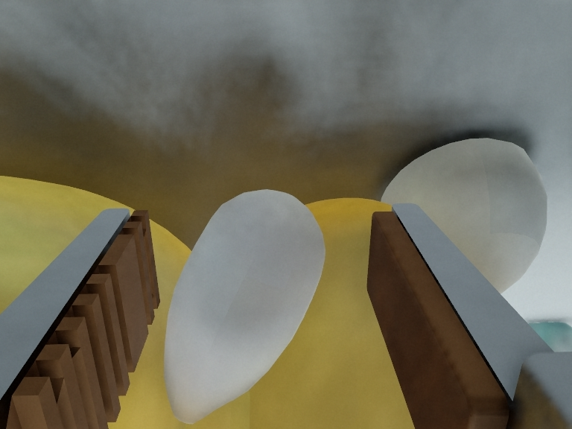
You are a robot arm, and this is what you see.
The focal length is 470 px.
> Depth-wise, how much farther is point (x=368, y=178) than point (x=207, y=377)?
Something like 4.8 cm.
> Point (x=284, y=201) is how far from point (x=196, y=342)?
The distance is about 2.6 cm.
> how far away is point (x=196, y=342) from the camera in this shot
Depth: 7.2 cm.
> Estimate the distance from the camera to point (x=504, y=13).
Looks like 7.7 cm.
> Point (x=284, y=201) is how far from the camera?
The depth is 7.0 cm.
> How far is point (x=146, y=427) from where the picture was taken?
About 8.1 cm.
> How far off is point (x=278, y=395) from whoever took this picture?
I'd say 8.1 cm.
